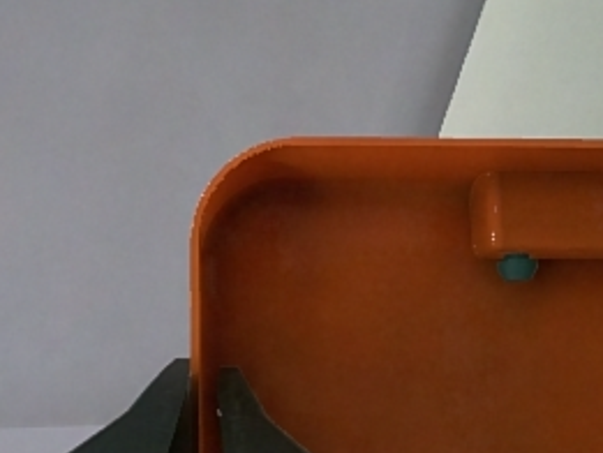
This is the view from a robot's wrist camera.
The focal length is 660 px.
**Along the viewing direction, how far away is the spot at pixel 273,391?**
15.5 cm

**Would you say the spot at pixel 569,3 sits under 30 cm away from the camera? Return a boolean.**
false

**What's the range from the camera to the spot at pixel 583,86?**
42.4 cm

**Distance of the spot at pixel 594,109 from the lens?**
41.4 cm

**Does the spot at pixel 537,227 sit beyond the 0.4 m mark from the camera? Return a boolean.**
false

